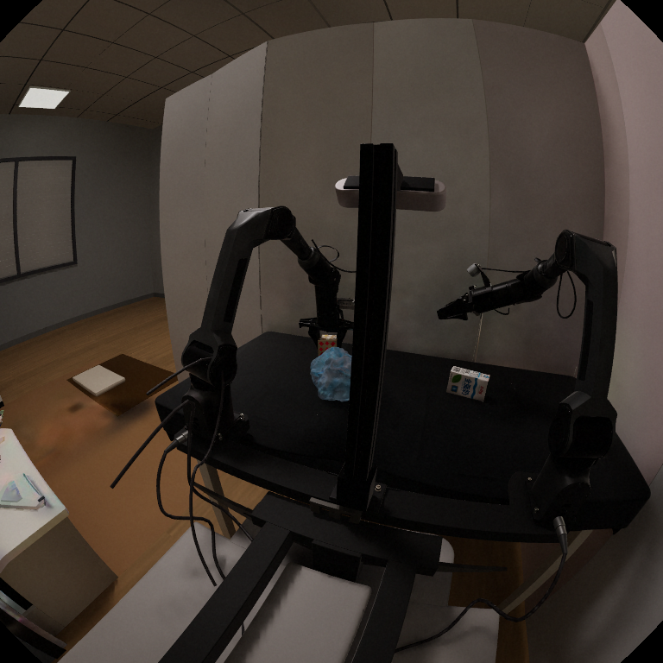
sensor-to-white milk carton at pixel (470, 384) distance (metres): 0.725
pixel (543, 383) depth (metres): 0.791
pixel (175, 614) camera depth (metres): 0.275
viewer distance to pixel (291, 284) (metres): 1.115
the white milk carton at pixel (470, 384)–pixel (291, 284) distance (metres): 0.715
